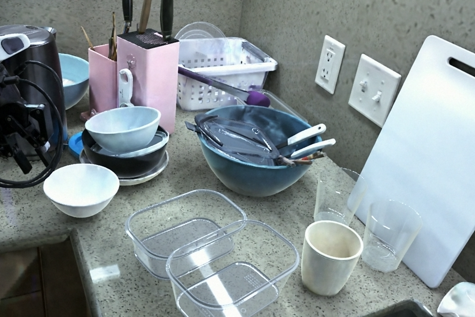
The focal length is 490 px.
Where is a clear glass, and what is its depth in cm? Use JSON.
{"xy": [346, 189], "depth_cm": 94.5}
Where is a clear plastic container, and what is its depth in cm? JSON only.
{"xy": [224, 281], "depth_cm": 77.8}
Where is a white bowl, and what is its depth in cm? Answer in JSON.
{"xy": [94, 195], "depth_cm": 90.1}
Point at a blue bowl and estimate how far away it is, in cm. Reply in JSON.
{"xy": [228, 173], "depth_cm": 92.3}
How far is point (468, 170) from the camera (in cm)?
77.7
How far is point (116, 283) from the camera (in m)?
0.749
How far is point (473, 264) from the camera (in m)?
0.842
